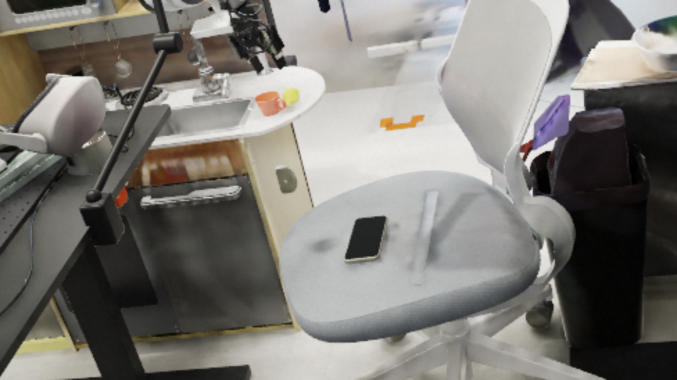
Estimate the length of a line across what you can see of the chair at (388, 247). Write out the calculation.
True span ≈ 59.8 cm
Endpoints: (278, 261), (574, 224)
Apparent span = sqrt((574 - 278)^2 + (261 - 224)^2) = 298 px
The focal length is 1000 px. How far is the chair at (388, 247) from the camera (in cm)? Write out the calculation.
Depth = focal length * true span / apparent span = 1000 * 59.8 / 298 = 200.7 cm
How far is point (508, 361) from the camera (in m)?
2.09
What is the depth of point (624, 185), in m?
2.08
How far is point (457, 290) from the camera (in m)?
1.78
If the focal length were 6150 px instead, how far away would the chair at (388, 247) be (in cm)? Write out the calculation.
Depth = focal length * true span / apparent span = 6150 * 59.8 / 298 = 1234.1 cm
